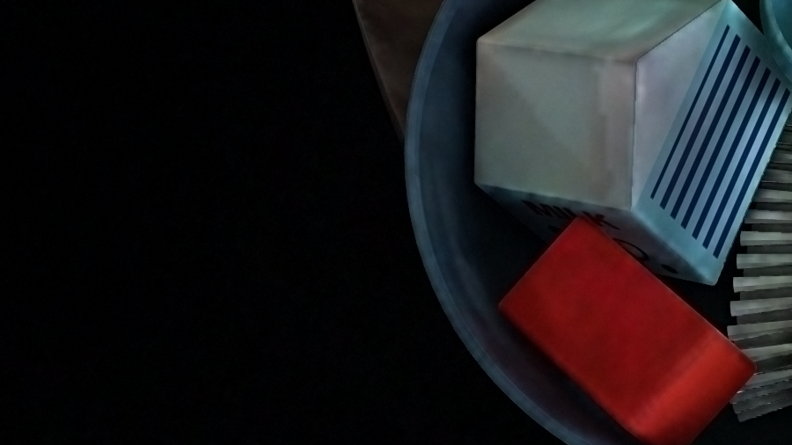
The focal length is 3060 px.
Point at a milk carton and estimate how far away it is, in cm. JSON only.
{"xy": [629, 99], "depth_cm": 72.0}
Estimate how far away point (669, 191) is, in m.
0.73
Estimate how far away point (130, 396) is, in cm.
191.7
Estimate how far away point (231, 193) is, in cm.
195.9
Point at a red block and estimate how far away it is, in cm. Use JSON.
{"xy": [607, 342], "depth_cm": 72.3}
